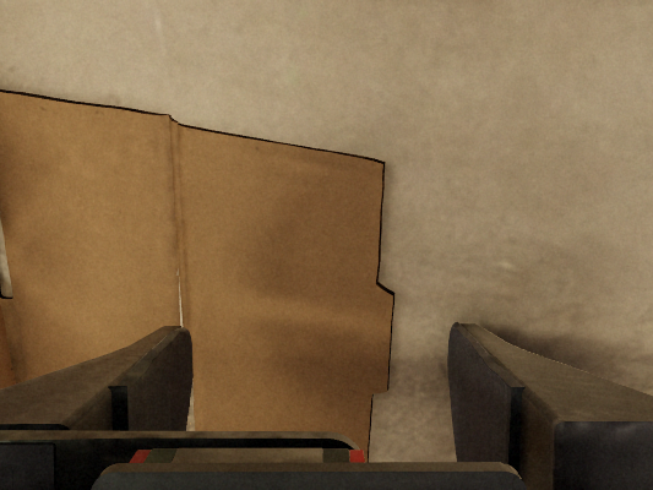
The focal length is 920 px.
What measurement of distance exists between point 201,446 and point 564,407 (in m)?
0.051

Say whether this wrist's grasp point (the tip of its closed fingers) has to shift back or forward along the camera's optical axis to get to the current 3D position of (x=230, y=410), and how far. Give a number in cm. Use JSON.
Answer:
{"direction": "forward", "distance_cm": 3.5}

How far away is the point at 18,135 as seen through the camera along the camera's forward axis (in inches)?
8.79

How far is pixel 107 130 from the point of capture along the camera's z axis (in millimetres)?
213

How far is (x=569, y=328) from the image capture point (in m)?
0.191

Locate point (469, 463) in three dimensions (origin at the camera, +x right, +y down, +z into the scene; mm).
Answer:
(17, 26, 108)

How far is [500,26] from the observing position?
17.1cm

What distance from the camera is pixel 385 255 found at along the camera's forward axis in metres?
0.201

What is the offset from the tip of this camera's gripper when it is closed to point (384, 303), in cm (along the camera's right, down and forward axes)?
(1.4, -2.0, 0.2)

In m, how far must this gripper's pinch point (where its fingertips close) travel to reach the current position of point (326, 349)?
0.016

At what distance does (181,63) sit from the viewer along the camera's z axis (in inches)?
7.87

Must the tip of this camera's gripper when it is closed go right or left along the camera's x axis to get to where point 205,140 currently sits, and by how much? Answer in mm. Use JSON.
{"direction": "left", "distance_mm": 26}

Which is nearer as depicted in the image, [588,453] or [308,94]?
[588,453]

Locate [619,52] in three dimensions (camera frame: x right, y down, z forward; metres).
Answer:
(0.052, -0.034, 0.164)

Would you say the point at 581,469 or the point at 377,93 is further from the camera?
the point at 377,93

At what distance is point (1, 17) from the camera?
21.3cm

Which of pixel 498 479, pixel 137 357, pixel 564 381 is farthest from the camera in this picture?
pixel 137 357

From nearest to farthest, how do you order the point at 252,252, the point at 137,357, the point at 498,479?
the point at 498,479
the point at 137,357
the point at 252,252

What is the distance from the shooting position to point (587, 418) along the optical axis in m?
0.125

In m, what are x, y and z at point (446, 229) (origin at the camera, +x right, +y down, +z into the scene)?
(0.025, -0.003, 0.193)

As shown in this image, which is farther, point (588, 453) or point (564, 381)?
point (564, 381)

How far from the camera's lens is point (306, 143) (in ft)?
0.645

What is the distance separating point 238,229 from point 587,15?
0.090 m

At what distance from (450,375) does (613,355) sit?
34mm

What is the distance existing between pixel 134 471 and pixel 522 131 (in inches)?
4.12

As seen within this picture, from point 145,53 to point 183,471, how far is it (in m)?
0.120

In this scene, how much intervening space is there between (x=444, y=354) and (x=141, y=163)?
0.082 metres
